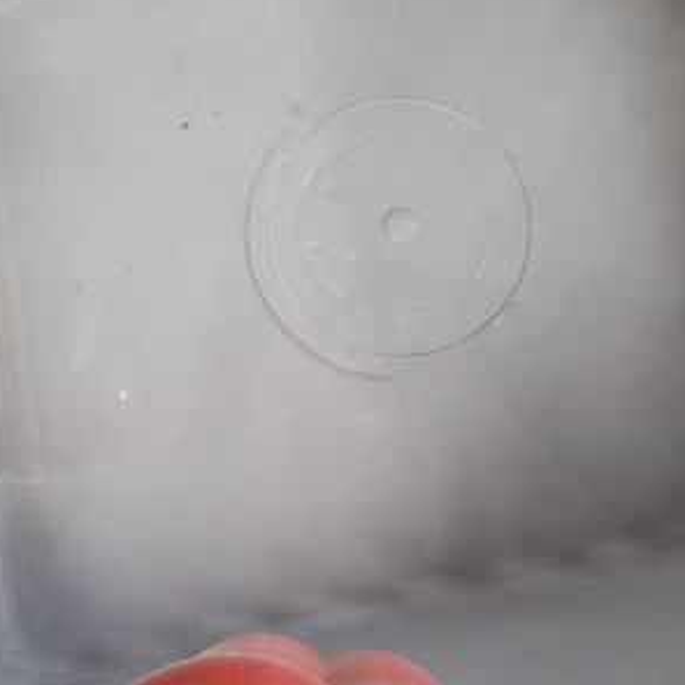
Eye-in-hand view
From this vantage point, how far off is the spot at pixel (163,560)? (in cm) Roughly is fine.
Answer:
22 centimeters.
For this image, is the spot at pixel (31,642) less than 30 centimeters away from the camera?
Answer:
Yes.
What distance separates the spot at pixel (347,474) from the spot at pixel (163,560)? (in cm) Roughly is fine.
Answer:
4 centimeters.
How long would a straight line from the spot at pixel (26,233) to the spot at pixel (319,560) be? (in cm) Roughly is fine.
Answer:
9 centimeters.
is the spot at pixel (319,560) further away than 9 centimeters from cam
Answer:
Yes.
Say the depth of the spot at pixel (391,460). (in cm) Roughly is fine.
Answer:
22 centimeters.
